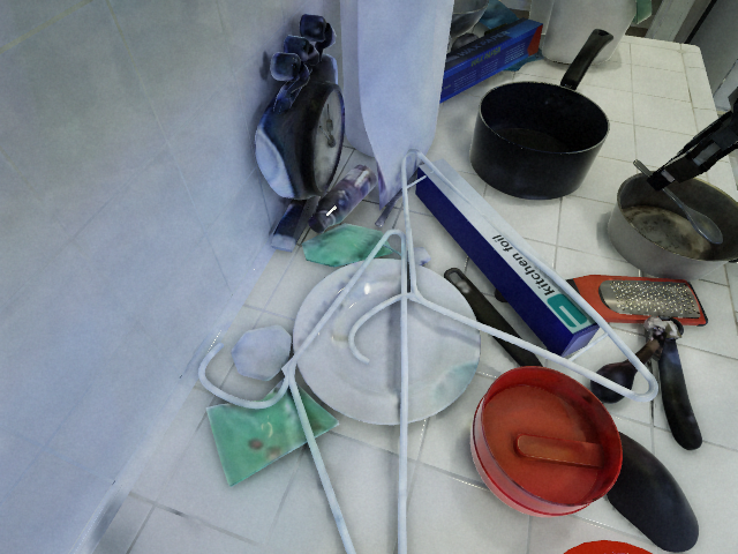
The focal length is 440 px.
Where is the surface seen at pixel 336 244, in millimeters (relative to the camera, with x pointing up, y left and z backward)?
(44, 44, -594)

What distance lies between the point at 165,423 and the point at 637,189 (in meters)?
0.675

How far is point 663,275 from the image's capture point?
0.563 meters

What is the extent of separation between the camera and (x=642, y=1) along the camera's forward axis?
76.6 cm

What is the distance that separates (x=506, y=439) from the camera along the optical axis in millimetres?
414

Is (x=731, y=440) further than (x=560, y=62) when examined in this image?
No

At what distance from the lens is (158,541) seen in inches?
15.40

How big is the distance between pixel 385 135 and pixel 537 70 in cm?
48.4

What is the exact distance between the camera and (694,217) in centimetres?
55.9

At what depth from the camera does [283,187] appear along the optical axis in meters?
0.519

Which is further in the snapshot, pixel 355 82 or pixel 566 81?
pixel 566 81

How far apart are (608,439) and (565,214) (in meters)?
0.351

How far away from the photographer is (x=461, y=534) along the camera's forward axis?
0.397 m

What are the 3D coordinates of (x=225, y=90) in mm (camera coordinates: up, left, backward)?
(176, 136, -417)

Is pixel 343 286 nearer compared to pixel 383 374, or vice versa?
pixel 383 374

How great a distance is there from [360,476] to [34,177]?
0.356m

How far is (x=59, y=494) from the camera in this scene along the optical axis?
1.138 feet

